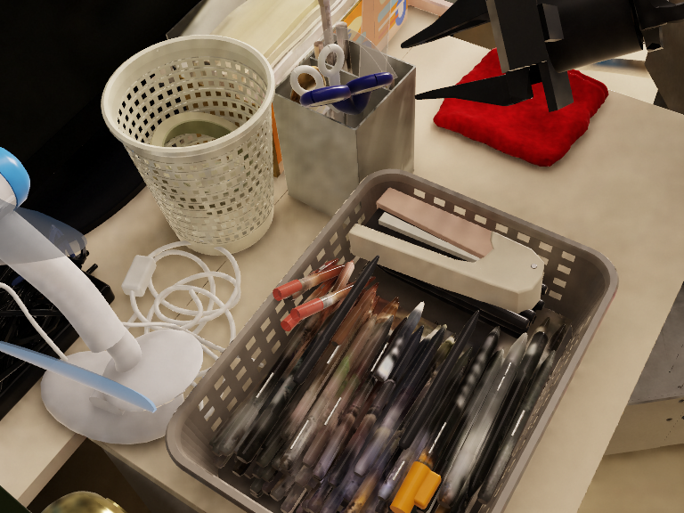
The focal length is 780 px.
Looking through the camera, the pen seen at (488, 459) is about 20.6 inches away.
Looking through the camera, the blue scissors seen at (342, 100) is about 23.7 inches away.
Looking through the camera, the surface at (228, 374) is about 22.1 inches away.
Looking through the camera, the round white basket seen at (234, 232) is about 26.6 inches away.
Looking through the camera, the stapler seen at (409, 232) is about 24.7 inches away.
Looking through the camera, the surface at (514, 249) is about 23.9 inches away.
